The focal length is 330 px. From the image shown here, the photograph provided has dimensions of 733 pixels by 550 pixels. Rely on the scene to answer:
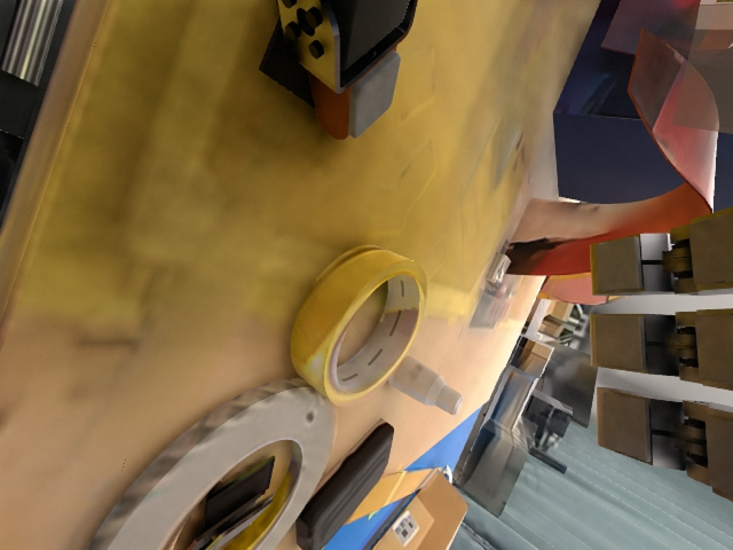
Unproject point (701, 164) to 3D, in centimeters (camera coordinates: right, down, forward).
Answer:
(27.5, -9.1, 27.2)

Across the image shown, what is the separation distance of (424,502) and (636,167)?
2.098 ft

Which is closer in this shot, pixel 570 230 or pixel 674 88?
pixel 674 88

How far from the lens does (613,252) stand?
0.567 feet

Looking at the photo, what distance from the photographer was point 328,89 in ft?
0.358

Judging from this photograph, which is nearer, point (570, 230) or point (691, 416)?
point (691, 416)

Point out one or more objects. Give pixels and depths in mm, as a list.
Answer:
- brown cardboard box (420, 520): 578 mm
- flat light grey ring (221, 444): 142 mm
- small white bottle (416, 377): 275 mm
- yellow tape roll (362, 270): 161 mm
- black block (369, 456): 274 mm

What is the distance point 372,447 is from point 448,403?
76mm

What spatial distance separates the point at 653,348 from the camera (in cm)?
15.8

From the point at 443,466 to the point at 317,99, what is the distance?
883 mm

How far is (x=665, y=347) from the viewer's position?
0.516 feet

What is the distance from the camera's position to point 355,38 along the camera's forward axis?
86mm

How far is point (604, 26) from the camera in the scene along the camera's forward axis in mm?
380

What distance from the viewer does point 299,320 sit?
0.534 feet

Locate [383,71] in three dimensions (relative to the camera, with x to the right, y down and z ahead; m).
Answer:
(0.005, -0.065, 0.106)

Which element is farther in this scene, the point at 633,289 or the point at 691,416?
the point at 633,289

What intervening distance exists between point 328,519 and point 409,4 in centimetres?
30.6

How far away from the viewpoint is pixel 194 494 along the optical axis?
0.458 ft
